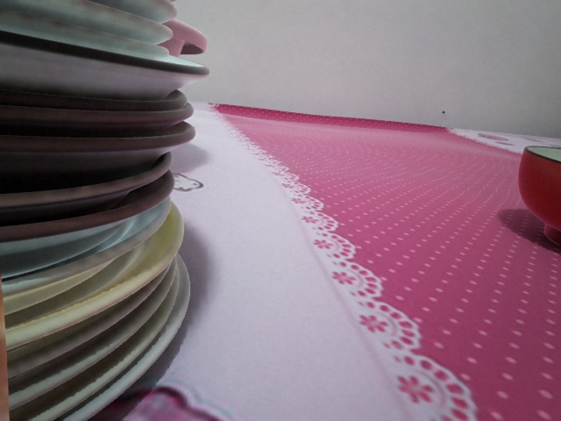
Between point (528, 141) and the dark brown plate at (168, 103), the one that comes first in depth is the dark brown plate at (168, 103).
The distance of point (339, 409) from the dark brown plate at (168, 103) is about 11cm.
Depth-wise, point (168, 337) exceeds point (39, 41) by 7cm.
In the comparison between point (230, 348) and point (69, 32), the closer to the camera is point (69, 32).
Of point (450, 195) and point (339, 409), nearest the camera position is point (339, 409).
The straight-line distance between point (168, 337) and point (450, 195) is 37cm.
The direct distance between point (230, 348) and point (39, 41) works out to 12cm.
